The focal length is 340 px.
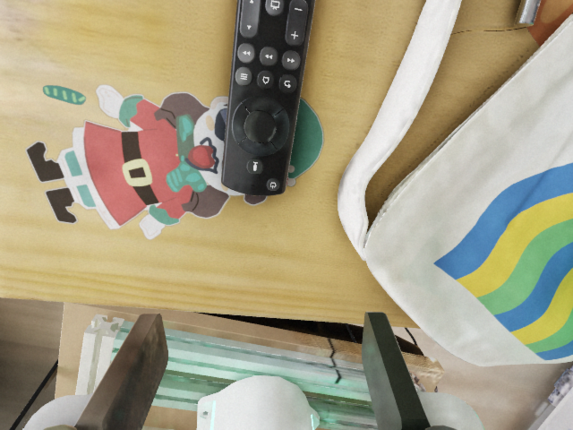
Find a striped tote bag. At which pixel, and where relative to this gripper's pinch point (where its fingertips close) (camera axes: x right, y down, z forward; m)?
[498,270], offset (0.155, 0.002, 0.119)

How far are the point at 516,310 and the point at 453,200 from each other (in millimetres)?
108

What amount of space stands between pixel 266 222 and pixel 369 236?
0.211 ft

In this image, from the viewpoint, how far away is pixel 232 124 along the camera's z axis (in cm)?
17.8

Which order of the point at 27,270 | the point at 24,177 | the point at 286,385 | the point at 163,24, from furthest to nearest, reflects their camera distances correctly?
the point at 286,385 > the point at 27,270 > the point at 24,177 > the point at 163,24

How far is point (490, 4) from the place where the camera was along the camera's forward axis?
18.1cm

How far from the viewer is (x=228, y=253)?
220 millimetres

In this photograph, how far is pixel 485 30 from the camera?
186 mm

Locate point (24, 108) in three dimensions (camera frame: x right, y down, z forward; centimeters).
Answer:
(-13.7, -5.6, 17.8)

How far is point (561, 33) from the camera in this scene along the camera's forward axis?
0.590ft

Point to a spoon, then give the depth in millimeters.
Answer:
(527, 10), 176 millimeters

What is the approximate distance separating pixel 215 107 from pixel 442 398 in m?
0.17

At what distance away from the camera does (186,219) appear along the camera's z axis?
0.685 ft

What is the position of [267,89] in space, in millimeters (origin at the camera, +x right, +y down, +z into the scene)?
(-10, -63, 171)

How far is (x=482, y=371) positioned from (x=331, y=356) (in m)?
1.50

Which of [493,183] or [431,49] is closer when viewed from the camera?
[431,49]

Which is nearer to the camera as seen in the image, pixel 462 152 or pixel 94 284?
pixel 462 152

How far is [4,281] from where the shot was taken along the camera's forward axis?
0.21 metres

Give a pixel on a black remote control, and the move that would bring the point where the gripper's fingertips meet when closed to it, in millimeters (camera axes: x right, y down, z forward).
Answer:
(261, 64), offset (-5, -111, 49)

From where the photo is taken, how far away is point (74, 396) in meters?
0.08
